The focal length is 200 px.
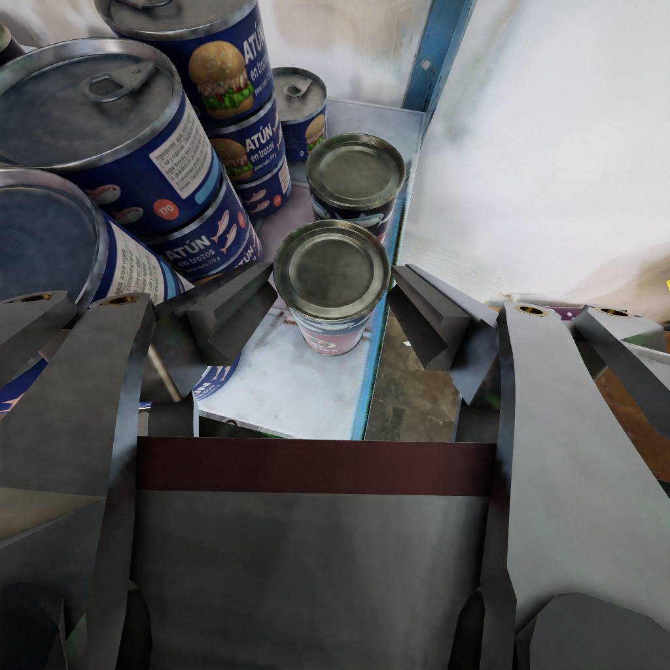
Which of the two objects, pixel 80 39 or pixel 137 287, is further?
pixel 80 39

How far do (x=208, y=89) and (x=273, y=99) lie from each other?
49 millimetres

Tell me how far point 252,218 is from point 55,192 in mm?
146

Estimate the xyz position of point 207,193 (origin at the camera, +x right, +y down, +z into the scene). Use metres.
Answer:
(-0.073, -0.081, 0.115)

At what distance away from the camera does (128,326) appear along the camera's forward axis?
3.5 cm

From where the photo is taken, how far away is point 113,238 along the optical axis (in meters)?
0.073

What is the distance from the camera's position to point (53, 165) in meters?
0.076

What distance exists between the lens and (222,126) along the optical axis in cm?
14.4

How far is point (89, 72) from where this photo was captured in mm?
99

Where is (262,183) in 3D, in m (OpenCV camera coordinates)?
(-0.064, -0.134, 0.179)

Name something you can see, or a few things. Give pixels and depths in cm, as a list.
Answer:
- metal can [324,284]: 9.5 cm

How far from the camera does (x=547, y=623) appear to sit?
0.010 m

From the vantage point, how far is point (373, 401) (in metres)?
0.719

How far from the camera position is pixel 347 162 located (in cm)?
11.7

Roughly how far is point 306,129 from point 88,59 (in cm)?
16.0

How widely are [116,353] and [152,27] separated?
0.660 ft

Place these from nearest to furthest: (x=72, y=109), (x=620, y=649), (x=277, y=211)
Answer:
1. (x=620, y=649)
2. (x=72, y=109)
3. (x=277, y=211)

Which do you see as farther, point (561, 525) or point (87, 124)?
point (87, 124)
